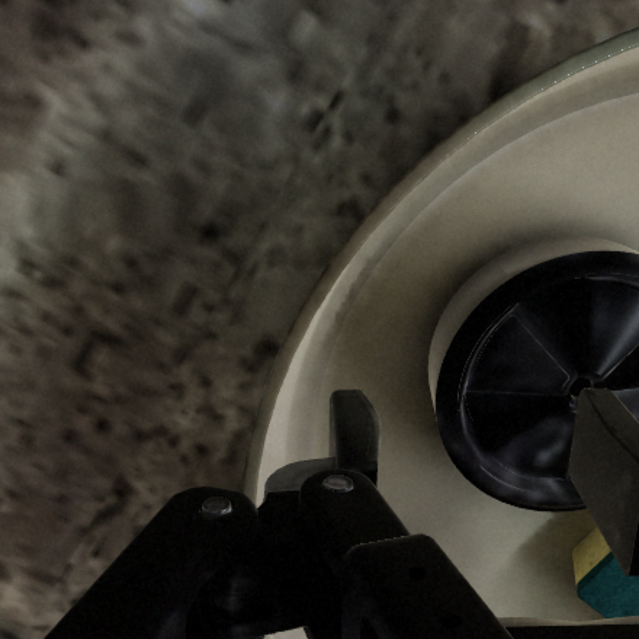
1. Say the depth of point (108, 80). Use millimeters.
Roughly 234 mm.
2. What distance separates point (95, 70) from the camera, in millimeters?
Roughly 233 mm.
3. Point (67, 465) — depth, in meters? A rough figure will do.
Roughly 0.27 m.
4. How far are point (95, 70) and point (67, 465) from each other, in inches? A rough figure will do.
Roughly 5 in.
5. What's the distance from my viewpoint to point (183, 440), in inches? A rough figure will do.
Roughly 11 in.
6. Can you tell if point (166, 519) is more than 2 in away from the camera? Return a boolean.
True
